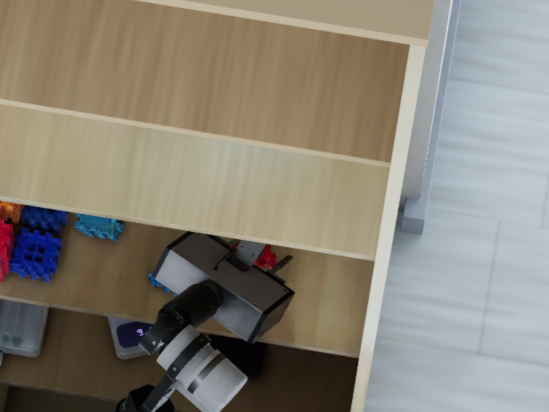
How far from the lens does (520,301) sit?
17.369ft

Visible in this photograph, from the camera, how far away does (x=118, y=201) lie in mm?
4135

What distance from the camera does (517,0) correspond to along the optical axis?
5439mm

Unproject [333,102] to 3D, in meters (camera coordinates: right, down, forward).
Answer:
(0.060, -0.105, 3.811)

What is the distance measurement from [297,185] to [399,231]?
119.2 centimetres

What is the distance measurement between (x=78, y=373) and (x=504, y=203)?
2.670 feet

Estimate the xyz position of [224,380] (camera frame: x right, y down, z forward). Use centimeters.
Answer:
(-5.6, 19.2, 414.8)

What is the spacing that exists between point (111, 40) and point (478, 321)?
5.114ft

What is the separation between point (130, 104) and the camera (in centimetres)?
380.7

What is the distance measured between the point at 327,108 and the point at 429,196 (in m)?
1.544

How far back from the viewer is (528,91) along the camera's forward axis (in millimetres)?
5395

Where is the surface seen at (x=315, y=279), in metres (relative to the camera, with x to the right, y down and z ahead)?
(0.049, 0.087, 4.477)

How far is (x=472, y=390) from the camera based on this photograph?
5.252 m

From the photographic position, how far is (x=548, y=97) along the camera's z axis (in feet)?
17.690

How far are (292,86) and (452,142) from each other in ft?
5.152

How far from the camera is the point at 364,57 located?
12.556 ft

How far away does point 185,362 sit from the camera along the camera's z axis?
4.149 metres
